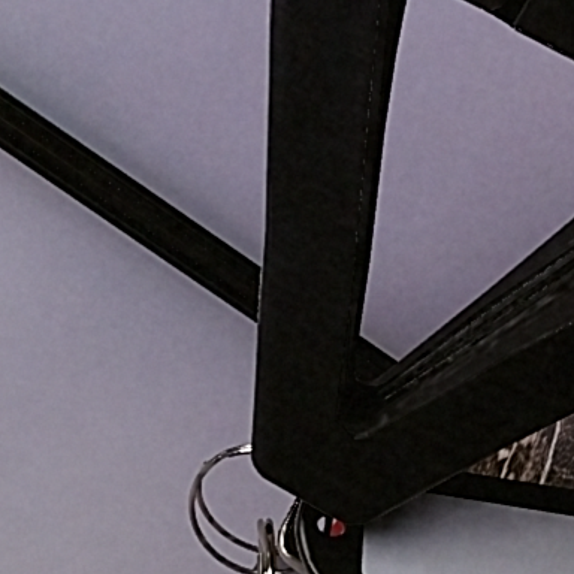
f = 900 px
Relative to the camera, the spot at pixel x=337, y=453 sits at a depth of 10.4 centimetres.
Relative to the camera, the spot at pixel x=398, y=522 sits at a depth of 11.5 centimetres.
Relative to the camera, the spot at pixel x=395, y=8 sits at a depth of 9.0 centimetres.
